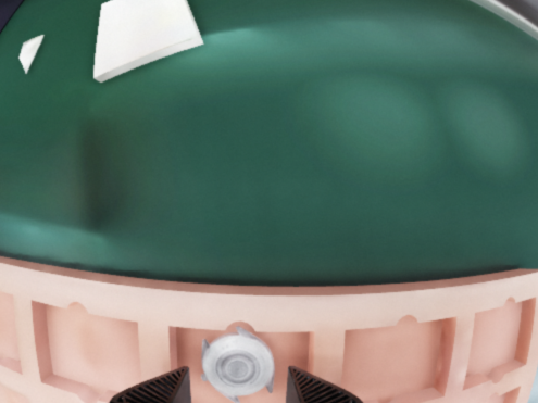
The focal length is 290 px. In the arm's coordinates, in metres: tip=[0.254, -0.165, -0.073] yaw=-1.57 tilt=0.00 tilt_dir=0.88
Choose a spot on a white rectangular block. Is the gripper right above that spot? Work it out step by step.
White rectangular block: pixel (160, 13)
Where the gripper would land: (239, 373)
Error right in the image ≈ -0.069 m
Error up in the image ≈ 0.257 m
Image right, in the arm's axes = (cos(yaw), sin(yaw)) = (cos(-1.57), sin(-1.57)) = (0.001, -1.000)
Image up, in the arm's axes = (-sin(yaw), cos(yaw)) = (1.000, 0.001)
Move = error right * image right + error up * image up = -0.069 * (0.001, -1.000) + 0.257 * (1.000, 0.001) = (0.257, 0.069) m
New position = tip + move = (0.254, -0.165) + (0.257, 0.069) = (0.511, -0.096) m
Distance to move = sqrt(0.257^2 + 0.069^2) = 0.266 m
Lined up (within 0.02 m)? 0.266 >= 0.02, so no
